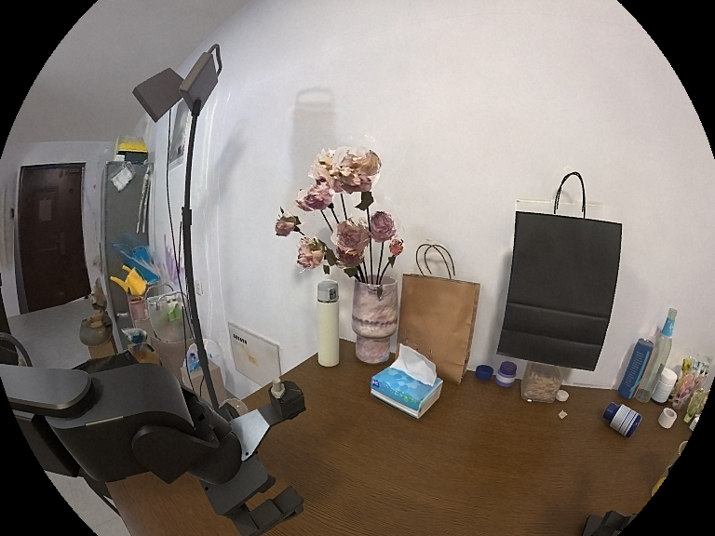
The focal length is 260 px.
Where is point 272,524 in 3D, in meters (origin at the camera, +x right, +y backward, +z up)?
(-0.070, -0.127, -0.210)

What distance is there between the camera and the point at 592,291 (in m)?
0.368

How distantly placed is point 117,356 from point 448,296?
1241 millimetres

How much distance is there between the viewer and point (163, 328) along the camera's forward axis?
1.292m

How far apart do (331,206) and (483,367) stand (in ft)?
1.976

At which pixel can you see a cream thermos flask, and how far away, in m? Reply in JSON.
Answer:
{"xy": [328, 316], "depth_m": 0.659}

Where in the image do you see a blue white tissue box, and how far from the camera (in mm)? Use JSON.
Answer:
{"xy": [399, 389], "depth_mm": 501}

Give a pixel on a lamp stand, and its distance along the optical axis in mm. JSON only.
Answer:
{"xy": [168, 83], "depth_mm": 554}

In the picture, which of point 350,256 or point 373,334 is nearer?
point 350,256

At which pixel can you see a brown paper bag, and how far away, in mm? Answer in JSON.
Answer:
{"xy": [438, 334], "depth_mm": 635}

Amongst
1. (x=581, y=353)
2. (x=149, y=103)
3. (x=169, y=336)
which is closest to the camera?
(x=581, y=353)

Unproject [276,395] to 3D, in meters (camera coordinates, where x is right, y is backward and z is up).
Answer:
(-0.070, -0.198, -0.111)

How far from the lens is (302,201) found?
1.769 feet

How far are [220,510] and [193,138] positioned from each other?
958 mm

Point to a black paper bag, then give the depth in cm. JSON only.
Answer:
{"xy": [545, 278], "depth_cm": 43.7}

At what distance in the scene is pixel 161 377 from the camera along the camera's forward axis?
0.135 m

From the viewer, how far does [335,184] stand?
0.457 m

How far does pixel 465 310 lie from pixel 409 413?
283 millimetres

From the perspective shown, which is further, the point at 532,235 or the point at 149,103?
the point at 149,103

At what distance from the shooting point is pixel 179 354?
53.65 inches

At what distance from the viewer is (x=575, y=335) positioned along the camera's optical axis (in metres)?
0.394

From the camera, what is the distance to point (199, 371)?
1.120 meters
